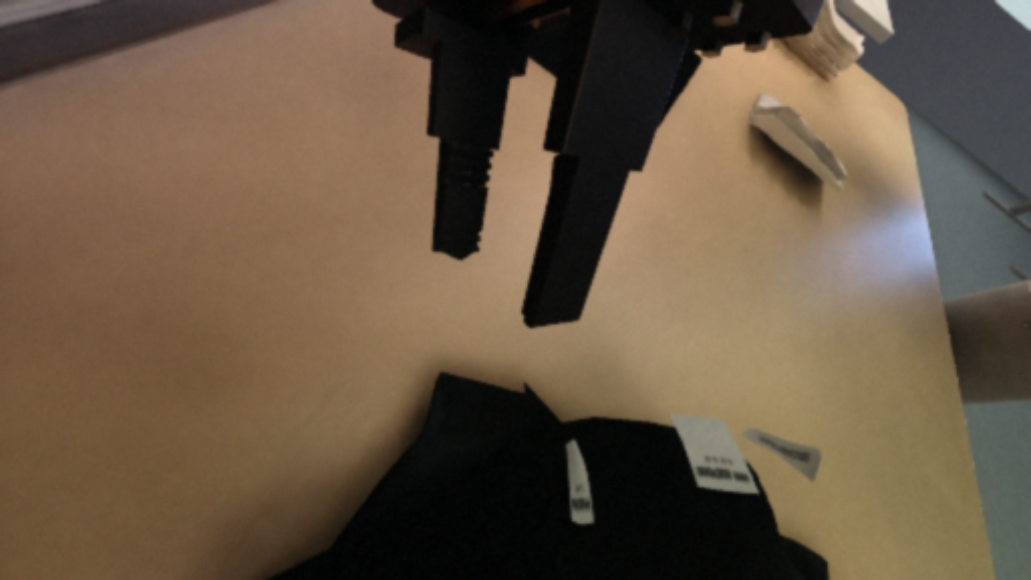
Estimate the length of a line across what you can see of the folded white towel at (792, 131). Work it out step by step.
Actual span: about 17.4 cm
Edge pixels: (755, 102), (845, 174)
Apparent span = sqrt((845 - 755)^2 + (174 - 102)^2) = 115 px
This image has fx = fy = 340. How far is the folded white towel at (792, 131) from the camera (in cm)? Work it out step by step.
Depth = focal length * actual span / apparent span = 340 * 17.4 / 115 = 51.4 cm
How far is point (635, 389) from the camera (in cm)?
27.8
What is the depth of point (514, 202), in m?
0.312
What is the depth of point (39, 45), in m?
0.213
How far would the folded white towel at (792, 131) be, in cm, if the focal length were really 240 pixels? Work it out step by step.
Depth = focal length * actual span / apparent span = 240 * 17.4 / 115 = 36.3 cm
